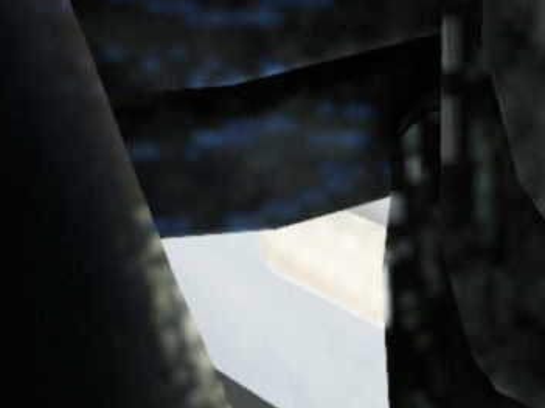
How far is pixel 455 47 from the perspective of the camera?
101 mm

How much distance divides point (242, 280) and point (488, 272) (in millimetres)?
677

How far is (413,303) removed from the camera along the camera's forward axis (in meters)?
0.114

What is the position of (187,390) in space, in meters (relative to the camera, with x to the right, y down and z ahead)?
(-0.003, 0.006, 0.064)

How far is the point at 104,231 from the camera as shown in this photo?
2.54 inches

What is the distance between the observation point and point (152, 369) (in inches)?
2.44

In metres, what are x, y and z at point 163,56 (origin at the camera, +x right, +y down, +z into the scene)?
(-0.006, -0.009, 0.110)

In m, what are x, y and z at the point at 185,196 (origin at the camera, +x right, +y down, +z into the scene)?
(-0.006, -0.001, 0.127)

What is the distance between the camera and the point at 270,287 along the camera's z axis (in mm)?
739

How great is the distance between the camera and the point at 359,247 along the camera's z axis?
0.534 meters

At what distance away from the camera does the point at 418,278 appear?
11.5 cm

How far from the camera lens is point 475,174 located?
0.096 m

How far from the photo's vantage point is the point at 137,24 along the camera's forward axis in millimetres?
108
